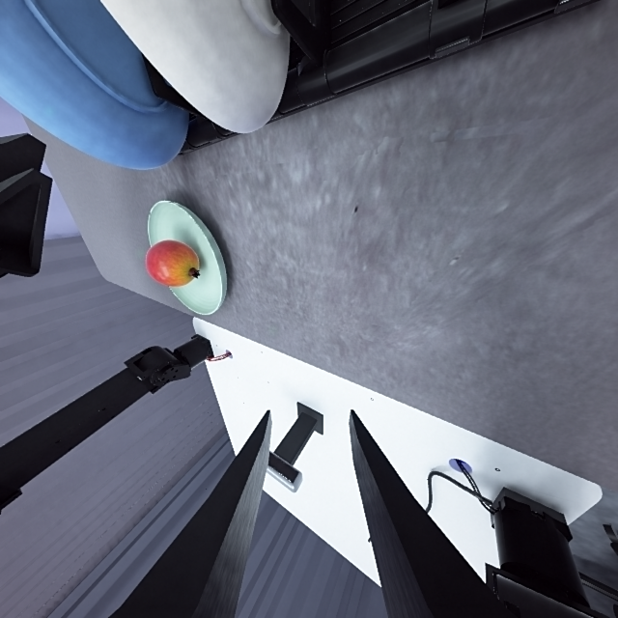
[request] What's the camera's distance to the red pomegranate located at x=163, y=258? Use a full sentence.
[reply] The depth of the red pomegranate located at x=163, y=258 is 334 mm.
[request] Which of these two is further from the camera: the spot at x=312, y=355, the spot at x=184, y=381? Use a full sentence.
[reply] Of the spot at x=312, y=355 and the spot at x=184, y=381, the one with the larger depth is the spot at x=184, y=381.
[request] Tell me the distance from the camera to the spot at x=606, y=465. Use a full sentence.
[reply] As far as I can tell, the spot at x=606, y=465 is 200 mm from the camera.
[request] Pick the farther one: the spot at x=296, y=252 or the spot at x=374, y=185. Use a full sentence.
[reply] Comparing how far the spot at x=296, y=252 and the spot at x=374, y=185 are from the camera, the farther is the spot at x=296, y=252.
